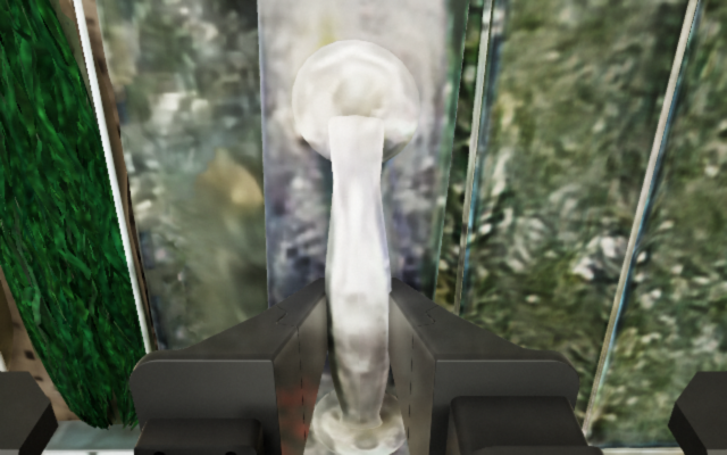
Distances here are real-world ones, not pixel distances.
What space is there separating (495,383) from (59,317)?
18.6 cm

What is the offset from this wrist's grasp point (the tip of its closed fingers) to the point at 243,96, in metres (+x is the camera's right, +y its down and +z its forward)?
(-0.041, -0.064, 0.011)

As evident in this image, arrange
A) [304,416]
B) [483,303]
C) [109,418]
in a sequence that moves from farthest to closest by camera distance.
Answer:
1. [109,418]
2. [483,303]
3. [304,416]

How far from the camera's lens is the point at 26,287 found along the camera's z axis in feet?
0.74

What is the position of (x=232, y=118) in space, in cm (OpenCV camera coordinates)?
(-4.5, -3.7, 20.1)

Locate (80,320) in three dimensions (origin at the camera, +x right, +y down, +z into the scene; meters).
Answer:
(-0.113, 0.037, 0.231)

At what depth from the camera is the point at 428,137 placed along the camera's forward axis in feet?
0.55

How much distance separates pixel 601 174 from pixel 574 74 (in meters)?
0.04

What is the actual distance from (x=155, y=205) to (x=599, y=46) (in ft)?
0.54

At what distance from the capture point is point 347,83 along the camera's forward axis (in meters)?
0.15

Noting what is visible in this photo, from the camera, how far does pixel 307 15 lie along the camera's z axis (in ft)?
0.50

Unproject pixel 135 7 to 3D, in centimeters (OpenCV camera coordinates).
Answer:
(-7.2, -6.9, 18.4)

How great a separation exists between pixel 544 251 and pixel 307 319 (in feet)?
0.40

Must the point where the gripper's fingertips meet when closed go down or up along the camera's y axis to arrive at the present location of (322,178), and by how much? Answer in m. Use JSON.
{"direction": "up", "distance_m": 0.034}

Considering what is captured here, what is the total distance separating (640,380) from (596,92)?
5.23 inches

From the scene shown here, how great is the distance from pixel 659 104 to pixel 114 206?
0.636ft

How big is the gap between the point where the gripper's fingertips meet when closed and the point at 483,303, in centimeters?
7.0

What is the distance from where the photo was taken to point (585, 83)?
19.9 cm

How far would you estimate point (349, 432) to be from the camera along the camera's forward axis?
21.0 centimetres

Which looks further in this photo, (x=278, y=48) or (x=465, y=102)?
(x=465, y=102)

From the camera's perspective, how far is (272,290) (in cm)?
18.9

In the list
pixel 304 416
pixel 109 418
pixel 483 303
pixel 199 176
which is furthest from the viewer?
pixel 109 418

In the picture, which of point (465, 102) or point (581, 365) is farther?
point (581, 365)

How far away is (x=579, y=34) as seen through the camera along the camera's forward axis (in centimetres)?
18.9

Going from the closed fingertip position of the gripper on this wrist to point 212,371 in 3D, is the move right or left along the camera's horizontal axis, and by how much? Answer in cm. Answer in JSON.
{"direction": "left", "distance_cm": 2.9}

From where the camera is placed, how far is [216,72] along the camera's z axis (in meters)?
0.19

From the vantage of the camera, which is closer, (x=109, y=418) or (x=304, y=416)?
(x=304, y=416)
